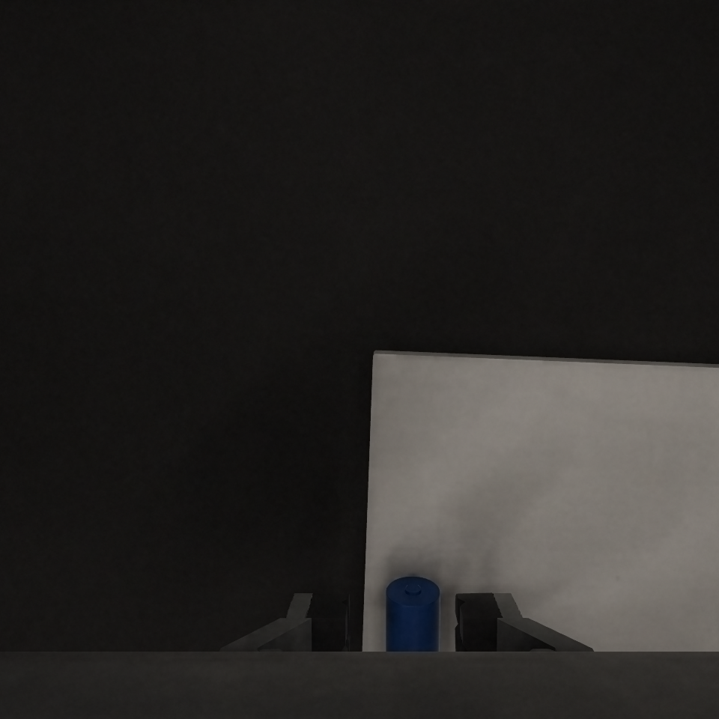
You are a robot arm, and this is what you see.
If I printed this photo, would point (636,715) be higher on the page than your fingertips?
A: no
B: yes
A
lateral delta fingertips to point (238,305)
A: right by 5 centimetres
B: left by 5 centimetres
B
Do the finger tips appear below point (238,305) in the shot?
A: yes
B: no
A
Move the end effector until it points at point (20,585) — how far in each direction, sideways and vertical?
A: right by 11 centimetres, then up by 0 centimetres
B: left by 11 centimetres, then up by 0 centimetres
B
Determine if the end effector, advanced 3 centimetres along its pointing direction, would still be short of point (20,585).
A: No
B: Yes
A
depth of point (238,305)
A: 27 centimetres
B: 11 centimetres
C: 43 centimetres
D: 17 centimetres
D
